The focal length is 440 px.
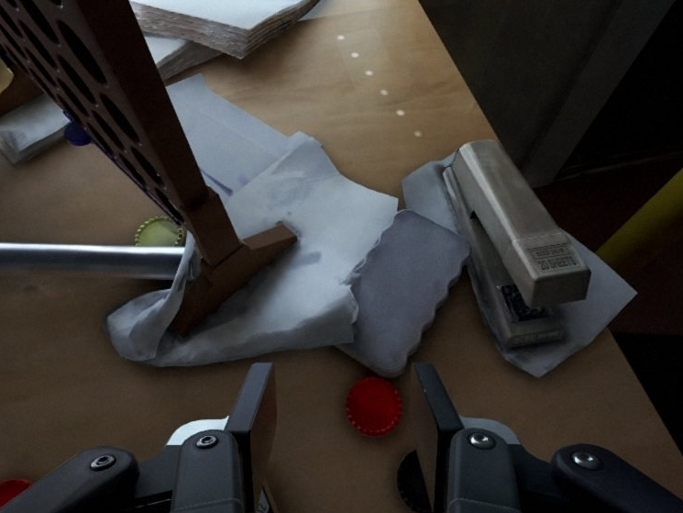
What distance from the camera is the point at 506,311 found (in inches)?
10.66

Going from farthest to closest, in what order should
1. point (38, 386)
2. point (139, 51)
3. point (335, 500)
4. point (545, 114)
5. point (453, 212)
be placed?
point (545, 114) → point (453, 212) → point (38, 386) → point (335, 500) → point (139, 51)

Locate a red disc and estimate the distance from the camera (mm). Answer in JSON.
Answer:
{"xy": [370, 415], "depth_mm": 249}

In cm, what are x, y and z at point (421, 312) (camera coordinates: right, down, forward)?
(4.8, 3.4, 26.5)

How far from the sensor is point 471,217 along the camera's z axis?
30.3 centimetres

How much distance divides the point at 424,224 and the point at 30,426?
26.5cm

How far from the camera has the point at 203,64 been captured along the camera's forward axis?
401 mm

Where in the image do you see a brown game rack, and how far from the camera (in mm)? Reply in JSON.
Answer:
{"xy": [88, 37], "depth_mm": 139}

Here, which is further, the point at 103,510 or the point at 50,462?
the point at 50,462

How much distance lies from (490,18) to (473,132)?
516 millimetres

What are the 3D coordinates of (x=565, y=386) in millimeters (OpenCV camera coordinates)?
(134, 78, 262)

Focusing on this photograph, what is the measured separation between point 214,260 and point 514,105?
0.901 m

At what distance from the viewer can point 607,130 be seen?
1162 mm

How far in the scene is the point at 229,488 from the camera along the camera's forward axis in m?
0.077

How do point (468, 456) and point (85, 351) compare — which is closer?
point (468, 456)

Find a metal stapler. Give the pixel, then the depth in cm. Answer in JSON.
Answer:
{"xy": [497, 231], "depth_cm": 26.4}

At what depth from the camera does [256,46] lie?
1.258 ft

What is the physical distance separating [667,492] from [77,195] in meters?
0.370

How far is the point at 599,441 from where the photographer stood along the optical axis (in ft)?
0.810

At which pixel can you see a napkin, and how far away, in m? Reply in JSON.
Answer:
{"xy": [602, 295], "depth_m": 0.281}

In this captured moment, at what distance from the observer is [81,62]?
0.170 meters

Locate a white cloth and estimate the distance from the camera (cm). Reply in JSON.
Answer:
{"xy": [280, 298], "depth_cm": 27.6}

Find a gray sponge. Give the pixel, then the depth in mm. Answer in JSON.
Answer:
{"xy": [408, 289], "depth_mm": 272}
